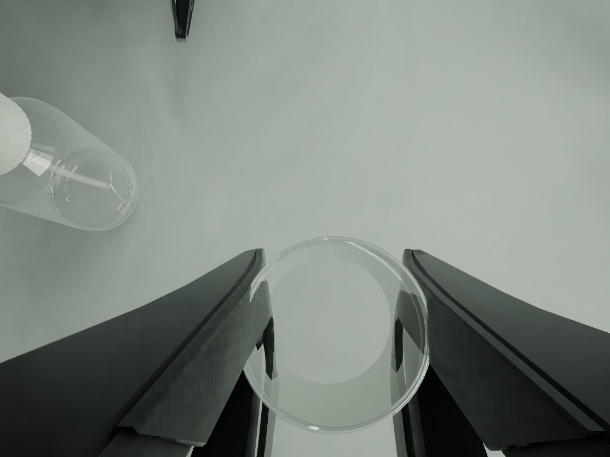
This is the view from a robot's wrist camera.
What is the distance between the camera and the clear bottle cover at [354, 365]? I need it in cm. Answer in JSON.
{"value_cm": 6.3}
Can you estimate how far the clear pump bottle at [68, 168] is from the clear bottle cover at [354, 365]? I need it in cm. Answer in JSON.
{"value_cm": 12.2}
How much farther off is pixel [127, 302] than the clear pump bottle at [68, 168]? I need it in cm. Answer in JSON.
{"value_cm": 5.9}
